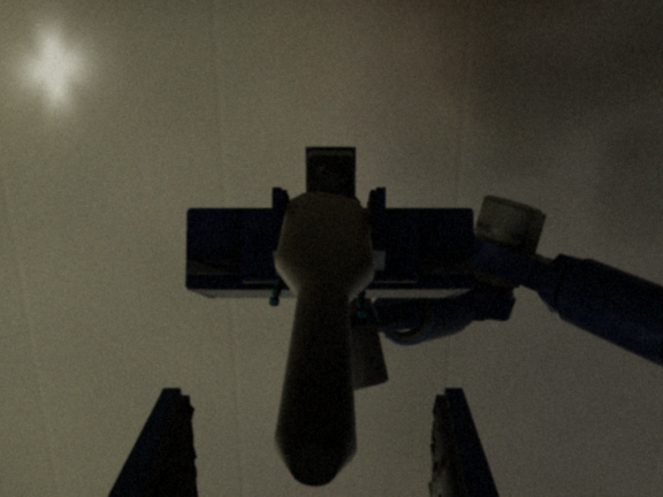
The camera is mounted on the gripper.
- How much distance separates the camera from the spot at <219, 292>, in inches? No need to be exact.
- 18 in
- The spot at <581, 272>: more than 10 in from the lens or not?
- yes
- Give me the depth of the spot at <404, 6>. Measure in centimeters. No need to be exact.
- 95 cm
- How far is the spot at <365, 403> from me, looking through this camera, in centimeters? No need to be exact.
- 118 cm
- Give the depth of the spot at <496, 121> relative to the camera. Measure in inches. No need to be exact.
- 39 in
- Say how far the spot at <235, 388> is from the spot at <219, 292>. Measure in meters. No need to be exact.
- 0.75 m
